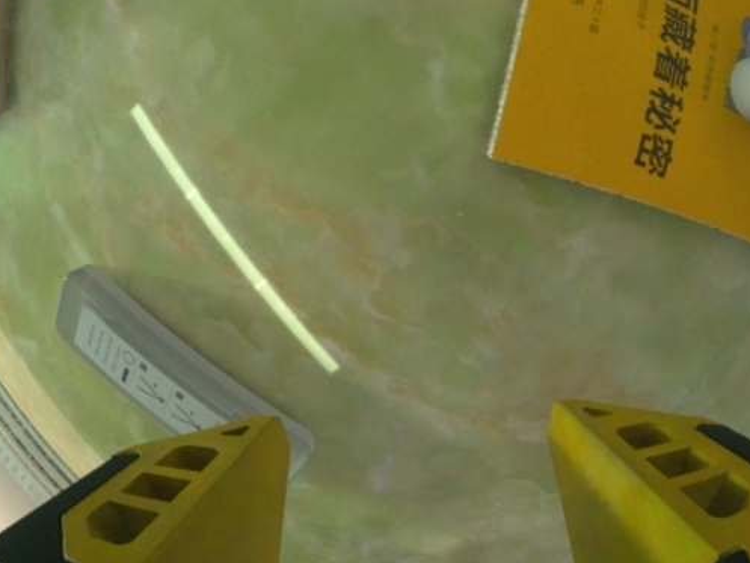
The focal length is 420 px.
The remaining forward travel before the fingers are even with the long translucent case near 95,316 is 0.055 metres.
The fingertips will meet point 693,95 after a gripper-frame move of 0.096 metres to the right, 0.080 metres up and 0.054 metres forward.
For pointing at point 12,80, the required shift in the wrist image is up.
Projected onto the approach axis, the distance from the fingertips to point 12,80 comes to 0.089 metres.
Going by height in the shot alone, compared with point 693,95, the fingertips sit lower.
